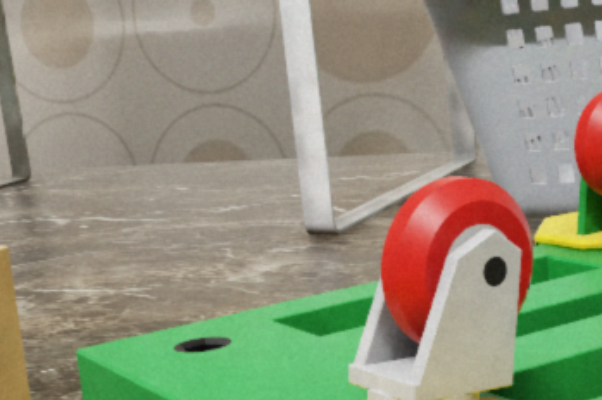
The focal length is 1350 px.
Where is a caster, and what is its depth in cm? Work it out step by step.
Location: (445, 295)
Edge pixels: (377, 284), (515, 324)
Apparent size = sqrt((515 - 377)**2 + (324 - 284)**2) = 144 px
Physical size ~ 2.4 cm
Distance from the camera = focal length * physical size / apparent size = 1350 * 2.4 / 144 = 22.5 cm
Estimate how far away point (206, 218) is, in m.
0.618
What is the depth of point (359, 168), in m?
0.751
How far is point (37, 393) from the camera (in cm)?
35.3
